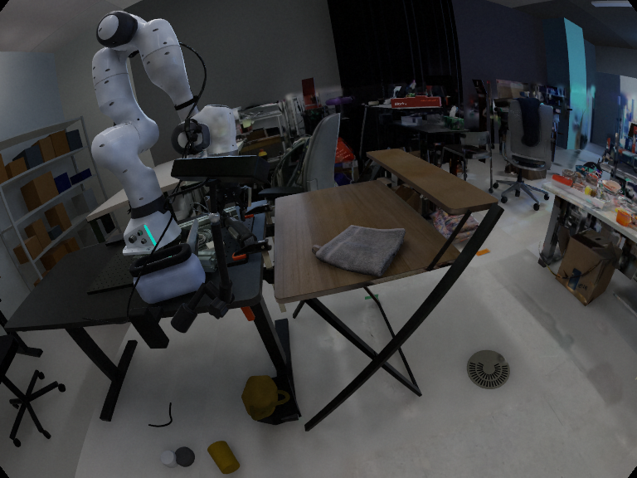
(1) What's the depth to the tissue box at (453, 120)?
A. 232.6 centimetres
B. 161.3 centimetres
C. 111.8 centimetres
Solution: B.
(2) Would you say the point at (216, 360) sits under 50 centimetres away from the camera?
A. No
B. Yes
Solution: A.
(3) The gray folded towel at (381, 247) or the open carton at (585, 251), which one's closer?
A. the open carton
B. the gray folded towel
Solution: B.
